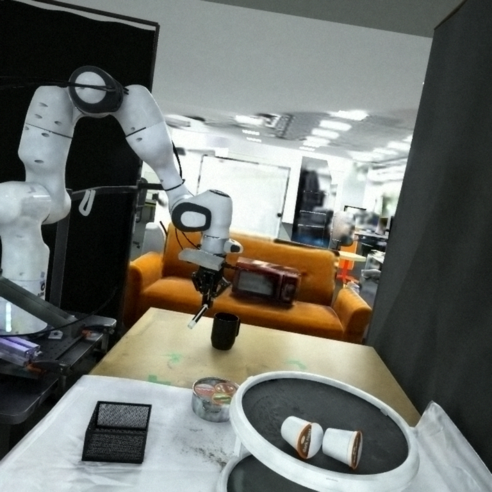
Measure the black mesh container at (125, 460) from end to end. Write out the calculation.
Real span ≈ 10.8 cm
Endpoints: (86, 430), (147, 434)
Span in pixels = √((147 - 86)² + (434 - 430)²) = 61 px
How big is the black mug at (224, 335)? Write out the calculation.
Real span ≈ 12.6 cm
Endpoints: (222, 350), (228, 313)
Span in pixels = √((228 - 222)² + (350 - 313)²) = 37 px
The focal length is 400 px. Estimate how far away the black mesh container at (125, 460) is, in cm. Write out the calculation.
Depth = focal length · real span / span in pixels = 400 · 10.8 / 61 = 70.8 cm
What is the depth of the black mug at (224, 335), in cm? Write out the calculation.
Depth = focal length · real span / span in pixels = 400 · 12.6 / 37 = 136.2 cm
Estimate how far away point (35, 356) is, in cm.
97.7
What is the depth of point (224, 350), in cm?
128.9
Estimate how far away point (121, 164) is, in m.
2.256
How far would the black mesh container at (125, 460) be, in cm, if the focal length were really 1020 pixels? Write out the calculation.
Depth = focal length · real span / span in pixels = 1020 · 10.8 / 61 = 180.6 cm
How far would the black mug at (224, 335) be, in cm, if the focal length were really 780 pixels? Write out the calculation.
Depth = focal length · real span / span in pixels = 780 · 12.6 / 37 = 265.6 cm
